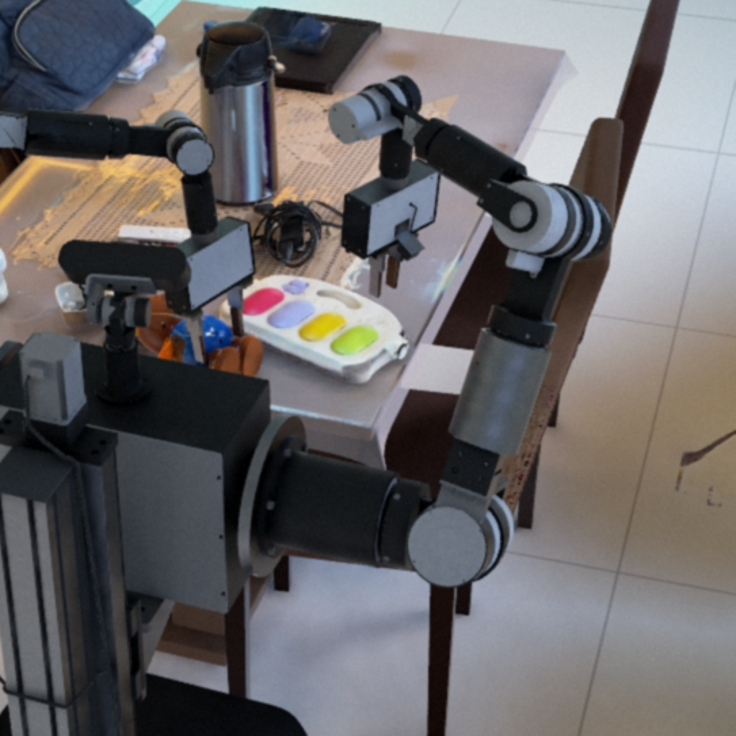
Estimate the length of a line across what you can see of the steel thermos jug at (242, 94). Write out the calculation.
Real size ≈ 31.0 cm
Edges: (238, 20), (249, 205)
Size in pixels = √((249 - 238)² + (205 - 20)²) = 185 px
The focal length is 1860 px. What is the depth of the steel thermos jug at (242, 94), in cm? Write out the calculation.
Distance from the camera = focal length · real size / size in pixels = 1860 · 31.0 / 185 = 311.7 cm
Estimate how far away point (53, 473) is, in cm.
208.7
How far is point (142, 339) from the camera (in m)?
2.72
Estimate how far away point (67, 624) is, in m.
2.17
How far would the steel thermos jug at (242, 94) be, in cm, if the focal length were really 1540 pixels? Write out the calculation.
Distance from the camera = focal length · real size / size in pixels = 1540 · 31.0 / 185 = 258.1 cm
